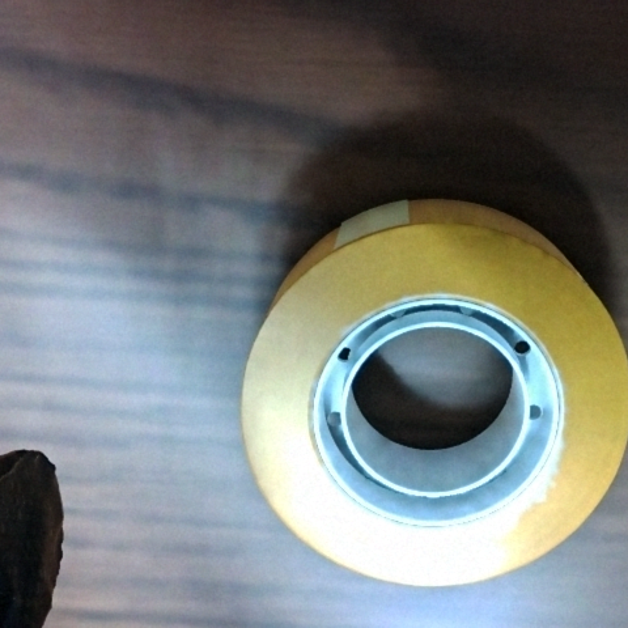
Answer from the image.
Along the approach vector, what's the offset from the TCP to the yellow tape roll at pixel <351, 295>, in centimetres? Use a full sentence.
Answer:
Measured along the approach axis, the fingertips are short of the yellow tape roll at pixel <351, 295> by 2.4 cm.
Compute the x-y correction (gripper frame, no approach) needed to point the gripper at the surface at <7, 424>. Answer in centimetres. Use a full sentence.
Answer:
It's 7.1 cm to the left and 1.5 cm down in the gripper's frame.
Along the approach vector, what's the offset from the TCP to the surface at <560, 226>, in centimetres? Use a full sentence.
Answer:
Measured along the approach axis, the fingertips are short of the surface at <560, 226> by 4.4 cm.
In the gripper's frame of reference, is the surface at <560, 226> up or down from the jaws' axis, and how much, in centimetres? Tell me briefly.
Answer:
The gripper should go 1.8 cm up.
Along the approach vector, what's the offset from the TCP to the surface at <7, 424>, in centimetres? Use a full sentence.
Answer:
Measured along the approach axis, the fingertips are short of the surface at <7, 424> by 4.1 cm.
